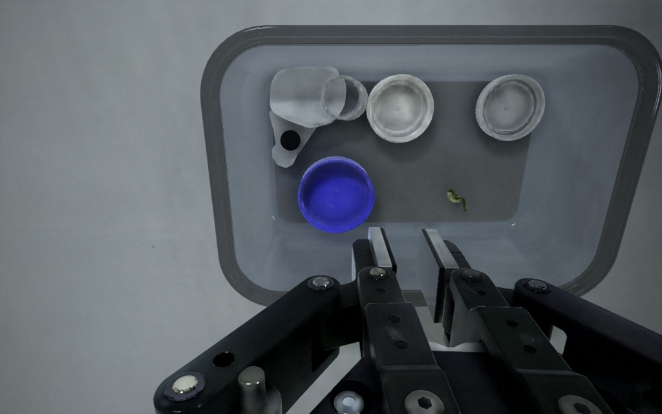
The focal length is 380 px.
Where along the depth axis is the blue bottle cap near [339, 196], counting from the camera? Give it in inches. Leave out the unit.
Answer:
8.1
Where along the depth axis is the translucent whitish scrap near [327, 95], counting from the camera? Give it in inches. Leave out the unit.
Answer:
7.3
Where along the depth axis is the spot at pixel [274, 151], counting from the camera? Give it in inches. Leave out the unit.
Answer:
7.7
Where along the depth axis is the white cap near [405, 99], counting from the camera? Give it in inches. Leave out the unit.
Answer:
7.5
Where along the depth axis is the spot at pixel [459, 282], counting from the camera? Give it in inches. Leave out the unit.
Answer:
4.5
Where along the depth axis is the spot at pixel [439, 293], counting from the camera? Give it in inches. Leave out the unit.
Answer:
5.1
Can you tell me which is farther away, the spot at pixel [211, 14] or the spot at pixel [292, 357]?
Answer:
spot at pixel [211, 14]
How far is the spot at pixel [381, 277] from me, looking through this camera? Give it in inches. Leave out the unit.
Answer:
4.5
